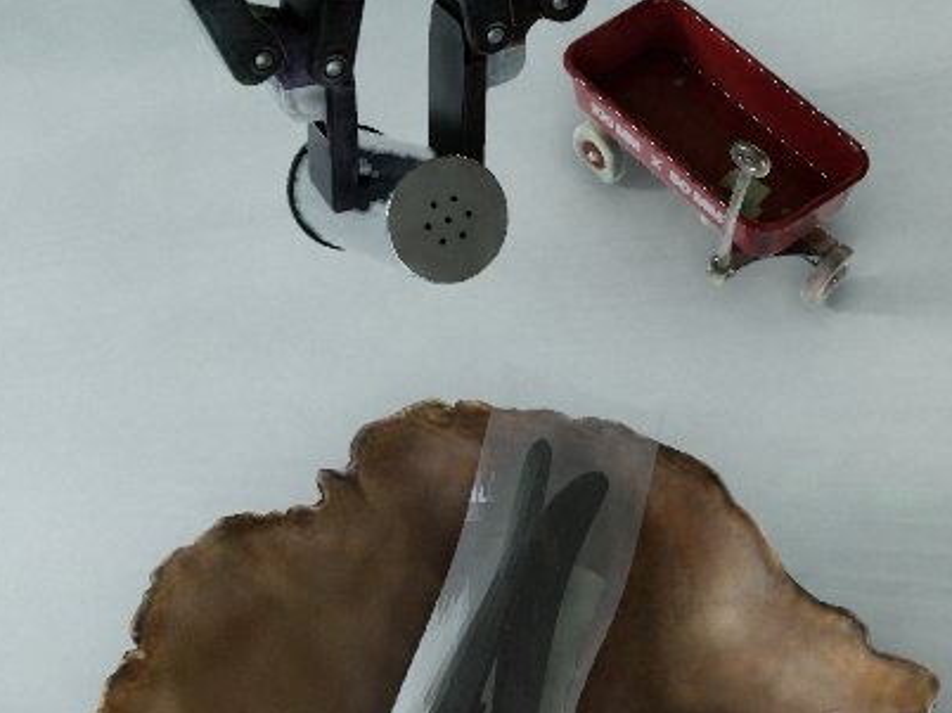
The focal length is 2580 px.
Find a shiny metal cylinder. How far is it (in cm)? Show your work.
Location: (425, 223)
Endpoints: (381, 262), (420, 144)
Span in pixels = √((420 - 381)² + (262 - 144)²) = 124 px
Actual span ≈ 3.1 cm
Distance from the camera = focal length · actual span / span in pixels = 2580 · 3.1 / 124 = 64.5 cm
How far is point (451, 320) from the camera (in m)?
0.83
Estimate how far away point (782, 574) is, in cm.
71.9
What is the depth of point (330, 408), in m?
0.82
